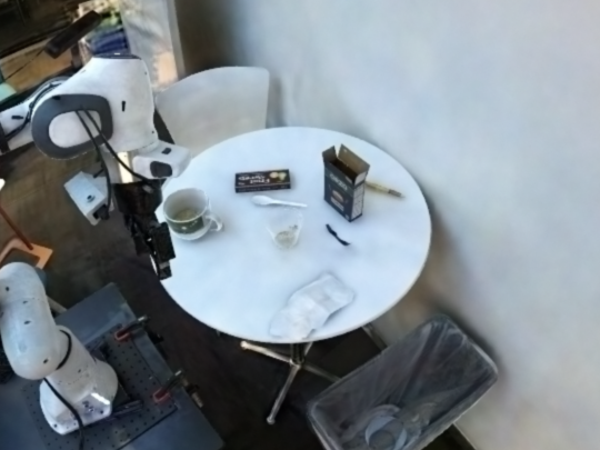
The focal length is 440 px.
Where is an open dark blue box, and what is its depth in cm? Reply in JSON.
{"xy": [341, 193], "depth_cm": 110.1}
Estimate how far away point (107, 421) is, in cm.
90.2
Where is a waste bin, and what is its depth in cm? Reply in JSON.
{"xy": [439, 372], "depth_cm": 140.6}
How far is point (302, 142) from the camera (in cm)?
135.6
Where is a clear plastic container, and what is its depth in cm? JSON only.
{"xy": [280, 219], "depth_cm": 108.8}
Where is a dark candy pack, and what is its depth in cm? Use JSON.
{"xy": [266, 177], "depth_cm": 121.9}
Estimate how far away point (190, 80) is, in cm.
161.1
